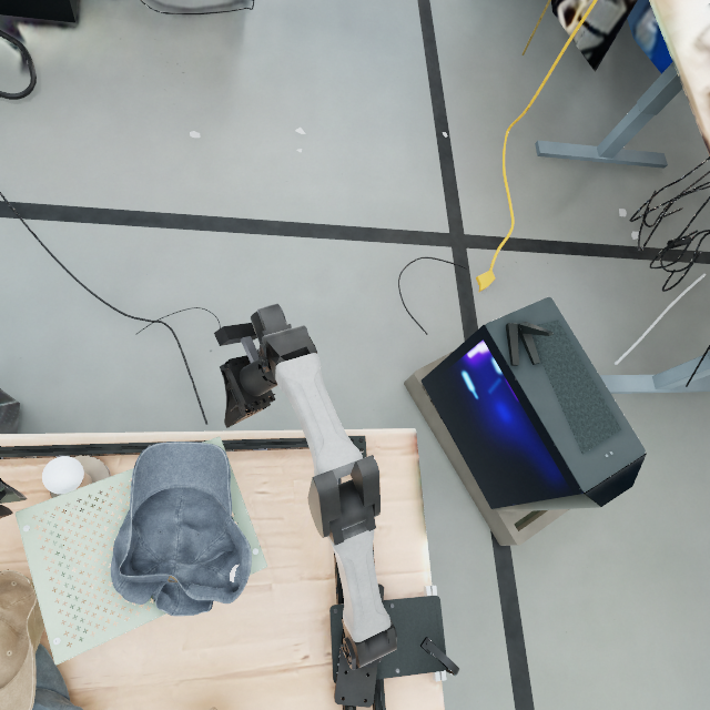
### Does the green perforated shelf @ (60, 641) sit beyond the 110 centimetres mark from the camera?
No

### Distance of the blue cap @ (183, 536) from camera < 46 centimetres?
No

### Give me the depth of the computer tower @ (500, 430). Report lengths in cm. Digits only.
165

### please estimate depth for the point at (269, 344)
Report lengths in cm. Digits only.
83

